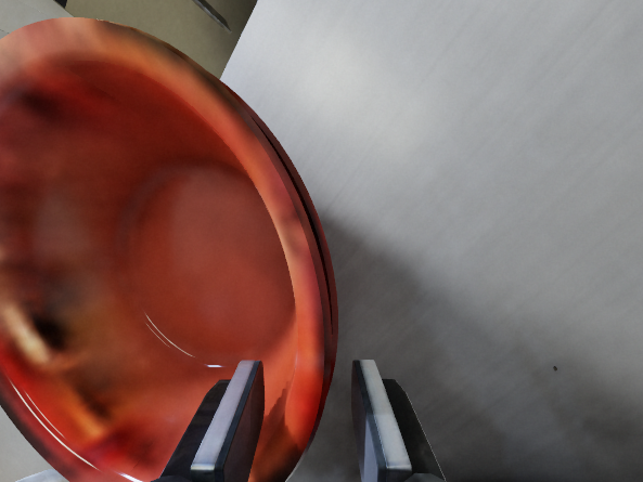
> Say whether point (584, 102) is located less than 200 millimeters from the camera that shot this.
Yes.
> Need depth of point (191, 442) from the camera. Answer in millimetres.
59 millimeters.
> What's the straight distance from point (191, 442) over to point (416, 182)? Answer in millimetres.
109 millimeters.
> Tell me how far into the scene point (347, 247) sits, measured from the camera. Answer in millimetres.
121 millimeters.
